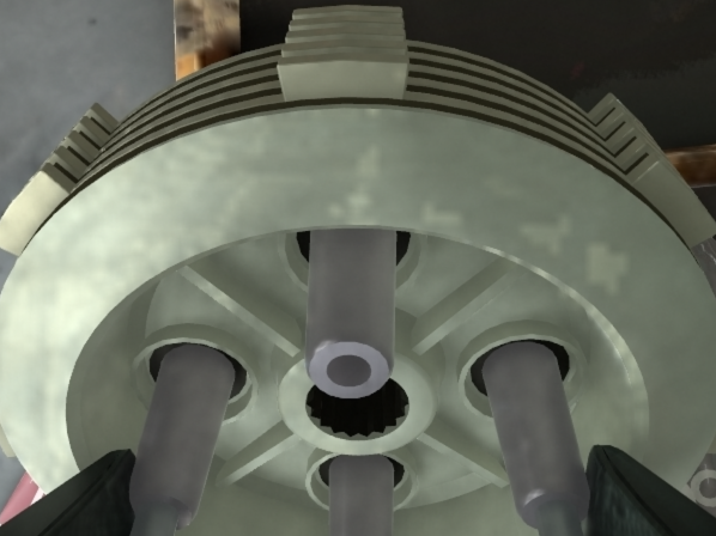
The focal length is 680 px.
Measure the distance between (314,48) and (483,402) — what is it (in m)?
0.071

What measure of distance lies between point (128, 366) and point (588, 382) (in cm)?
7.7

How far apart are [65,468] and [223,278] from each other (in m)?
0.037

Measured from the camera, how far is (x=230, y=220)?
7.6cm

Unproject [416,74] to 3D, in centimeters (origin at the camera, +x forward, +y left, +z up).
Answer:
(8.2, -0.7, 2.3)

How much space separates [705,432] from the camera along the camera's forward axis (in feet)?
0.327

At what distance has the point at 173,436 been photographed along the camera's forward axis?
0.099 metres

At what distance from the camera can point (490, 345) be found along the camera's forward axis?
0.108 metres

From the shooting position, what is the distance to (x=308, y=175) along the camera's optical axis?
0.242ft

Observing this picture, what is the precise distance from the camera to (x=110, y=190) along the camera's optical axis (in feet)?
0.253

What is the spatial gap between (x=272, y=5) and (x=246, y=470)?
0.311 metres

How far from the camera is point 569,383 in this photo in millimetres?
117

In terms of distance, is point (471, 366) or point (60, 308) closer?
point (60, 308)

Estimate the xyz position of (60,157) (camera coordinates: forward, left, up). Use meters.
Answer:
(0.084, 0.037, 0.014)

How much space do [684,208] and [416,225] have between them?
0.110ft

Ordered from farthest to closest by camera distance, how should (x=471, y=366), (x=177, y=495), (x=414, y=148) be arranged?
(x=471, y=366) → (x=177, y=495) → (x=414, y=148)

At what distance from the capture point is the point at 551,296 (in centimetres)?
10.7

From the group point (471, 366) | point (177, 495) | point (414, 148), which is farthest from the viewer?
point (471, 366)

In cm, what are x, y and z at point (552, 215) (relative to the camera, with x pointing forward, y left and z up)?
(7.6, -2.2, 0.6)

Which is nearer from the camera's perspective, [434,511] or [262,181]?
[262,181]

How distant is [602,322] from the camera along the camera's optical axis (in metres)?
0.085

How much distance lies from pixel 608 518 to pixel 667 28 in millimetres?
336
